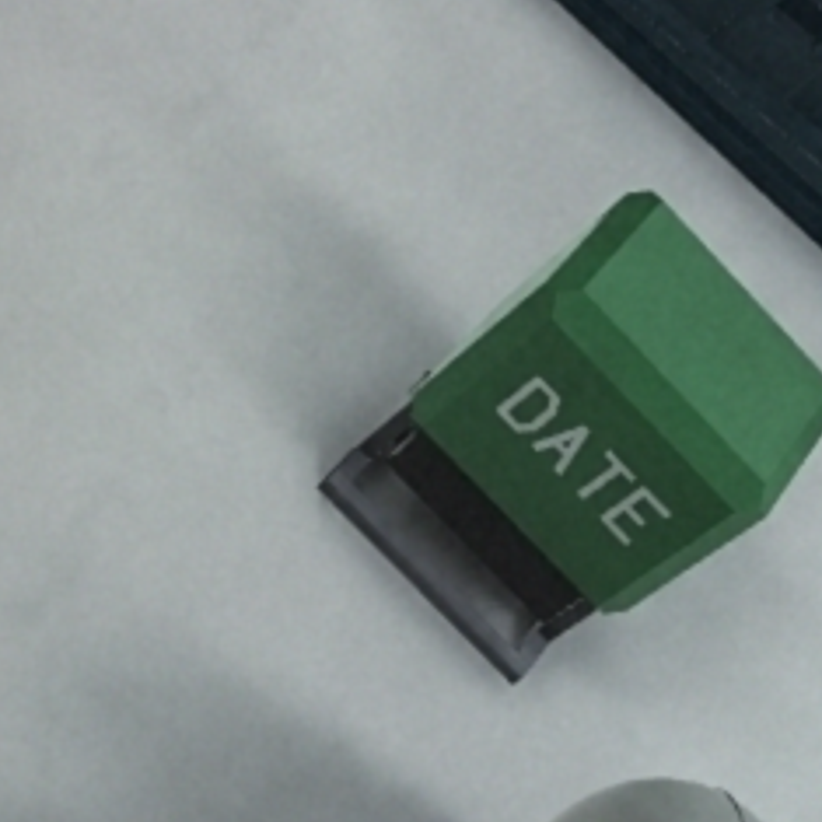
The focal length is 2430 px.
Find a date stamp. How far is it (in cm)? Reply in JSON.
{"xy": [620, 407], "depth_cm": 32.6}
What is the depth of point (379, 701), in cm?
35.0
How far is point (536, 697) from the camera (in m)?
0.370
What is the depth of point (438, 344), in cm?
39.0
